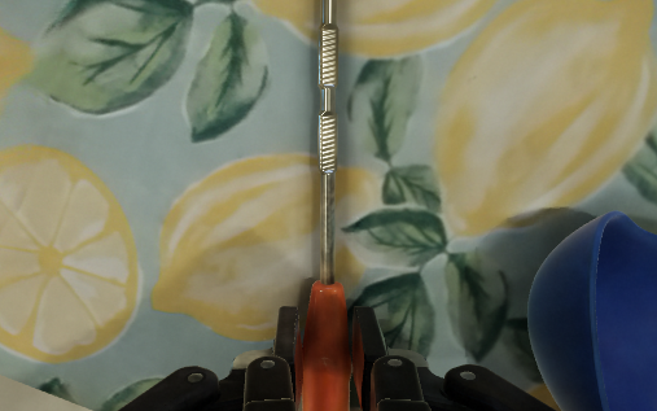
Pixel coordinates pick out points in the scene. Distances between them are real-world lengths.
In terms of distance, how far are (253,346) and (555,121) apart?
13.4cm

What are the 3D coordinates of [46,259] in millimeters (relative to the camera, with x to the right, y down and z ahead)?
(-102, 20, 188)

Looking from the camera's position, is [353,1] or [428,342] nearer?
[353,1]

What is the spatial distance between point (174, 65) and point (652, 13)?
15.5cm

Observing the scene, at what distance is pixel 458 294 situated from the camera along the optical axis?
197 mm

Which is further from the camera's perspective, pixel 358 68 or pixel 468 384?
pixel 358 68

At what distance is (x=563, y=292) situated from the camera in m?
0.151

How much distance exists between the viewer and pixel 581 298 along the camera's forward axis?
14.3cm

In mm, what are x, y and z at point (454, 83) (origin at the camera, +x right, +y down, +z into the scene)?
(41, -40, 178)

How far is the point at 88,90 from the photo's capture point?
17.4cm

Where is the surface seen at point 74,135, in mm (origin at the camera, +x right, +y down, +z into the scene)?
(-86, -24, 178)

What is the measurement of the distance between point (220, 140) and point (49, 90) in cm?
5.8

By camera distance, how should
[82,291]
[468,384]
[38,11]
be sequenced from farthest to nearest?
[82,291], [38,11], [468,384]

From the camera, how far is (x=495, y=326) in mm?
202

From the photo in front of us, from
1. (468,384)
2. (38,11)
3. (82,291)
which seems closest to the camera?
(468,384)

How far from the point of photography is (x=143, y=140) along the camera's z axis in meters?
0.179

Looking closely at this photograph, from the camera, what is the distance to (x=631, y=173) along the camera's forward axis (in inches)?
7.40

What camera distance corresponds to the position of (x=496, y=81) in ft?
0.585

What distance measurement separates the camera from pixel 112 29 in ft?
0.558

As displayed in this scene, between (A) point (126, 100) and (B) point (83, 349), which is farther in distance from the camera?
(B) point (83, 349)

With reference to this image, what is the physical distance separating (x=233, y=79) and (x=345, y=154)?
0.147 ft

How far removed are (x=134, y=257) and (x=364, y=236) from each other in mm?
83

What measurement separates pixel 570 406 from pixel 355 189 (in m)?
0.094
